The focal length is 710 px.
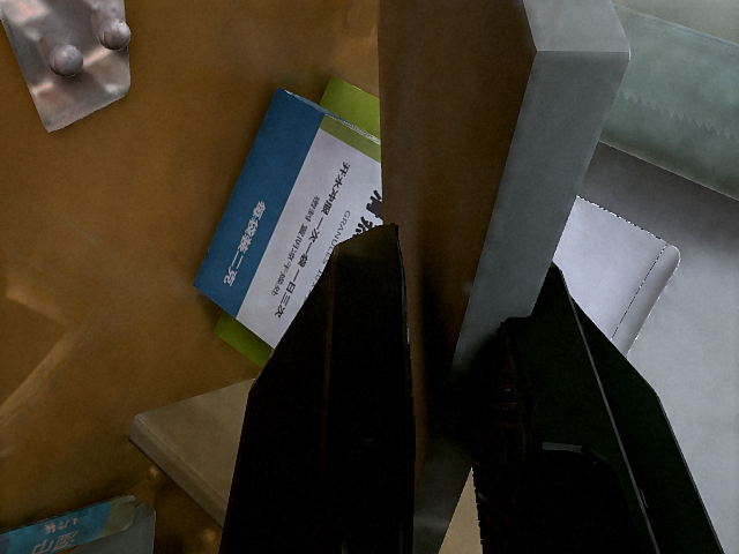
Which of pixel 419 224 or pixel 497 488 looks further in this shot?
pixel 419 224

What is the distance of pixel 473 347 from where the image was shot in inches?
2.84

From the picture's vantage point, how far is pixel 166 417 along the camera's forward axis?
330mm

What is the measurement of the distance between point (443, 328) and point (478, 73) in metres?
0.03

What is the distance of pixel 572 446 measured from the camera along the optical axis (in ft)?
0.18

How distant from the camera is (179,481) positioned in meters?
0.31

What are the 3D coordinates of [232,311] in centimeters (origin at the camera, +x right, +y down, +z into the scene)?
(-5.7, 1.4, 29.5)

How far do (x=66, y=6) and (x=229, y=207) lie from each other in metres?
0.11

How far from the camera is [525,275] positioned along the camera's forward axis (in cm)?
6.3

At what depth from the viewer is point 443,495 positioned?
100mm

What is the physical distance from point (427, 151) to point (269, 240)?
0.20m

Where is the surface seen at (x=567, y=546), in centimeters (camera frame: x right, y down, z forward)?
(1.7, 2.3, 6.1)

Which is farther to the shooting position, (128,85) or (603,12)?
(128,85)

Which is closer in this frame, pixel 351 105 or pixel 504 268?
pixel 504 268

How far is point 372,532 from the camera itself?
0.203 ft

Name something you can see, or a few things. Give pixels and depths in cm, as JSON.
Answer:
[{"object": "blue packet", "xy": [101, 514], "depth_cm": 32.6}]

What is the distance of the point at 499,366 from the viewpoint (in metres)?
0.07
